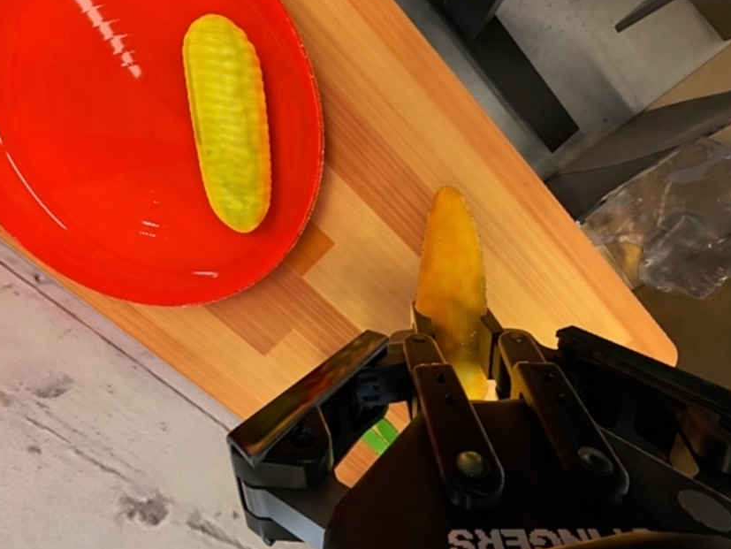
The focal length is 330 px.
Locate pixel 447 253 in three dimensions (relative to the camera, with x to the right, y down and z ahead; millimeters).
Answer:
(36, -9, 137)

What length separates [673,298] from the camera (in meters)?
0.662

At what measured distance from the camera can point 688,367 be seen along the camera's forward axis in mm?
538

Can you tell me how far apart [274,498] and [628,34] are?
89.4 cm

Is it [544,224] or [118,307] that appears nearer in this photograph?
[544,224]

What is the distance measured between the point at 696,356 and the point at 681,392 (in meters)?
0.694

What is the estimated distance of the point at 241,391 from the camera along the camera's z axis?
0.235m

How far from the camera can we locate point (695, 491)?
6.2 centimetres

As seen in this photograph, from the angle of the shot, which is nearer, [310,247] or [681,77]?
[310,247]

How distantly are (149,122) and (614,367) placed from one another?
22.7 cm

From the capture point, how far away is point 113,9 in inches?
6.43

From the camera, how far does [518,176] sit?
0.564 feet

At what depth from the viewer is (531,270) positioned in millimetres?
188

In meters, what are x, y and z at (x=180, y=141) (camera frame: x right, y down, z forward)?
(-0.094, -0.069, 0.179)

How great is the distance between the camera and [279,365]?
22.5 centimetres

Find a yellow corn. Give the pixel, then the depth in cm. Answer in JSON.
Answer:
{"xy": [209, 71], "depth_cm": 13.9}

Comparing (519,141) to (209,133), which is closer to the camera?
(209,133)

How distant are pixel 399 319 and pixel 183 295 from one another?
127 mm
